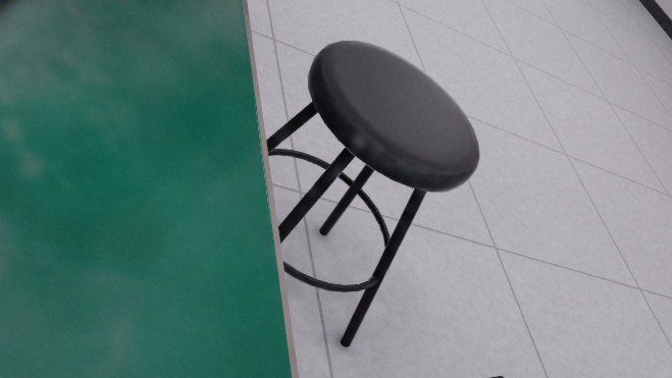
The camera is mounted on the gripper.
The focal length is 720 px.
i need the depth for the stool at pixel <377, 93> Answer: 1.12 meters
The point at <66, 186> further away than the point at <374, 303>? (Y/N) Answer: N
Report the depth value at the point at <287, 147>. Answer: 1.72 meters
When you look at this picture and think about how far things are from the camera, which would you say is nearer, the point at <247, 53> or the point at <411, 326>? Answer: the point at <247, 53>
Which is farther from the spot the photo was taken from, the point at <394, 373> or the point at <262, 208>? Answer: the point at <394, 373>
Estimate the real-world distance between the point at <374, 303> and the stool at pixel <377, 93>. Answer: 0.55 meters
